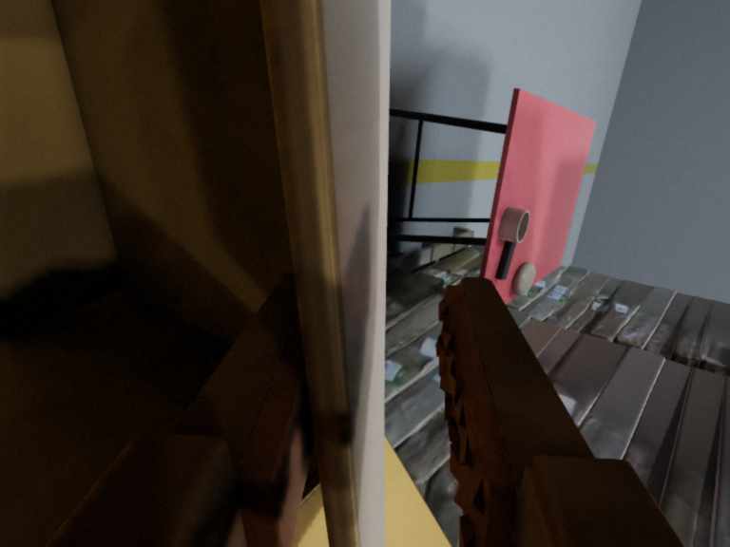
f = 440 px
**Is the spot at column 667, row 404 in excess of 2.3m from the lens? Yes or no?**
No.

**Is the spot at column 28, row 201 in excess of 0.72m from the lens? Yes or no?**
No.

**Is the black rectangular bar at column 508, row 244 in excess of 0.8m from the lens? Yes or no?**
Yes.

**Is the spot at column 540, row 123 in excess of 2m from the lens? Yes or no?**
No.

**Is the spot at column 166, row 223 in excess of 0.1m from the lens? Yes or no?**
Yes.

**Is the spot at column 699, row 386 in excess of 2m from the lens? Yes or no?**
No.

